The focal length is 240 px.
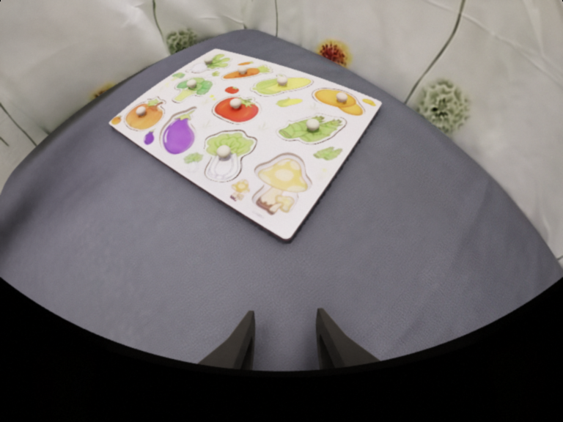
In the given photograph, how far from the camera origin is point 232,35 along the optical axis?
15.68 inches

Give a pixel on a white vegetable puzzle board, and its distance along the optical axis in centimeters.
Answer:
(279, 193), 21.0 centimeters

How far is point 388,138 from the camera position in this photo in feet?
0.833

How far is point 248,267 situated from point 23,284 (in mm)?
287

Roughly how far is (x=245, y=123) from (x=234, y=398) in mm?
262

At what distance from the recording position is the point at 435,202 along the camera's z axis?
0.215m

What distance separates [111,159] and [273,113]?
20.6cm

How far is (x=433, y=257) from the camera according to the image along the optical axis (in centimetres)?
18.7

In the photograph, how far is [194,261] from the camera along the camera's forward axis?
0.187m

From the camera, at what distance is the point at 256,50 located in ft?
1.167

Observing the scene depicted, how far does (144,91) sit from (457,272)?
0.471 meters

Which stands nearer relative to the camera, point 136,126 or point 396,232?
point 396,232

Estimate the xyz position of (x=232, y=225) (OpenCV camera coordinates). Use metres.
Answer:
(-0.041, 0.012, 0.202)

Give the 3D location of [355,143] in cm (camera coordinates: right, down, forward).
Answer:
(7.6, -7.0, 23.4)

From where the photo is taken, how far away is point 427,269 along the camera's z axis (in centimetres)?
18.2

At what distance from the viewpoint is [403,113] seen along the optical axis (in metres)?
0.279

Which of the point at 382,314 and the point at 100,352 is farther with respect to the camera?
the point at 382,314

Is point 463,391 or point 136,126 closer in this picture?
point 463,391
